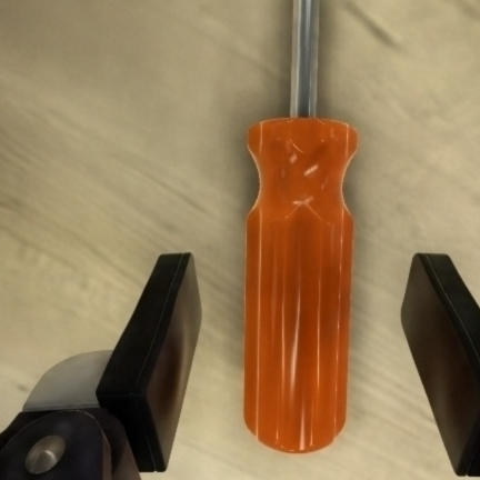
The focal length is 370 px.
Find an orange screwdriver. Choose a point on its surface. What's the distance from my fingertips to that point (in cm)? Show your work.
Where the fingertips would meet: at (302, 277), depth ~ 9.1 cm
Orange screwdriver: at (283, 275), depth ~ 9.0 cm
Ahead = object depth - fingertip depth = 9.0 - 9.1 = -0.1 cm
Right of the fingertips ~ -0.5 cm
Down from the fingertips ~ -0.1 cm
Distance = sqrt(ahead**2 + right**2 + down**2) = sqrt((-0.1)**2 + (-0.5)**2 + (-0.1)**2) = 0.5 cm
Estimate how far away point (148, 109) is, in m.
0.113
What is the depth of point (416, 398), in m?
0.132
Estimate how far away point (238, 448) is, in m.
0.135
